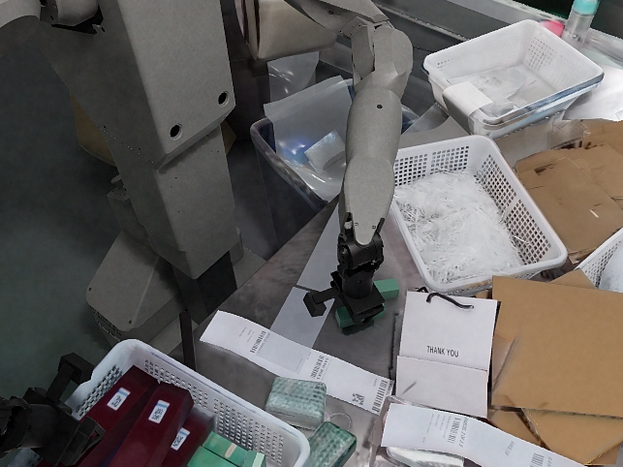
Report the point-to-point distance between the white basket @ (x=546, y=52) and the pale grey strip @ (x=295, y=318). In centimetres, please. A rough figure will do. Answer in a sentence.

In the real scene, the white basket @ (x=546, y=52) and the pale grey strip @ (x=295, y=318) are separated by 110 cm, point to point.

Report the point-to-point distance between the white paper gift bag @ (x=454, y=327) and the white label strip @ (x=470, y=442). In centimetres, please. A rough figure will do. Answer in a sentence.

In the real scene, the white paper gift bag @ (x=454, y=327) and the white label strip @ (x=470, y=442) are separated by 20 cm, point to point.

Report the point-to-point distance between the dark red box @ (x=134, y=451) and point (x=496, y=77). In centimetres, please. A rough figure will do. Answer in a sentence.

In the real scene, the dark red box @ (x=134, y=451) and point (x=496, y=77) are separated by 136 cm, point to point.

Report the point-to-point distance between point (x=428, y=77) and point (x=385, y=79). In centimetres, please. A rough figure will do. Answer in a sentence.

In the real scene, point (x=428, y=77) and point (x=385, y=79) are separated by 49 cm, point to point.

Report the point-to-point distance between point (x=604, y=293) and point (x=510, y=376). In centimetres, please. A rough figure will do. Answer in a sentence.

In the real scene, point (x=604, y=293) and point (x=510, y=376) are separated by 26 cm, point to point.

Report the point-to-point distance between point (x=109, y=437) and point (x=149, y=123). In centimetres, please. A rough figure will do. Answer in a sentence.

In the real scene, point (x=109, y=437) and point (x=149, y=123) are separated by 53 cm, point to point.

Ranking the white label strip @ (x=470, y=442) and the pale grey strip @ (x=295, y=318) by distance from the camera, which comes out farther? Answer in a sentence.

Between the white label strip @ (x=470, y=442) and the pale grey strip @ (x=295, y=318), the greater distance from the camera belongs to the pale grey strip.

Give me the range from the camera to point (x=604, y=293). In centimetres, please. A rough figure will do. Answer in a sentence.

Point (x=604, y=293) has a depth from the camera of 103 cm.

